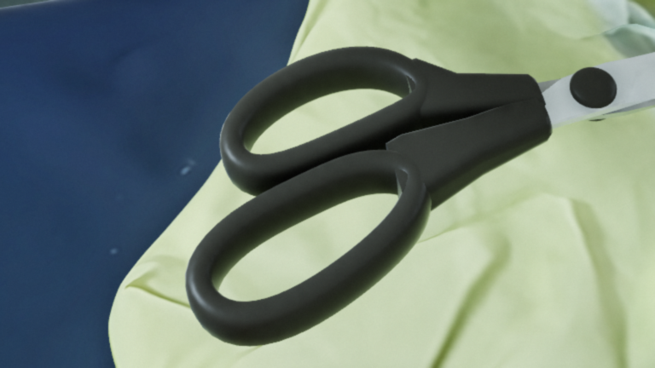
How far is the spot at pixel (x=438, y=227) from where the picture was taken? Tell me briefly.
Answer: Around 0.373 metres.
Farther one, the spot at pixel (x=587, y=343) or the spot at pixel (x=588, y=63)? Tell me briefly.
Answer: The spot at pixel (x=588, y=63) is further away.
how far away is the spot at pixel (x=427, y=41) from the spot at pixel (x=91, y=360)
Tell me briefly.
Answer: I'd say 0.139 metres.
From where the camera is, is the spot at pixel (x=427, y=41) the more distant one compared to the black handled scissors at (x=428, y=144)? (Y/N)
Answer: Y.
In this picture, how far from the camera is the spot at pixel (x=322, y=326)? Tell me briefly.
Answer: I'd say 0.346 metres.
how far away is the spot at pixel (x=91, y=360) from the camera in this shot
Tell me briefly.
Answer: The camera is 0.379 metres from the spot at pixel (x=91, y=360).
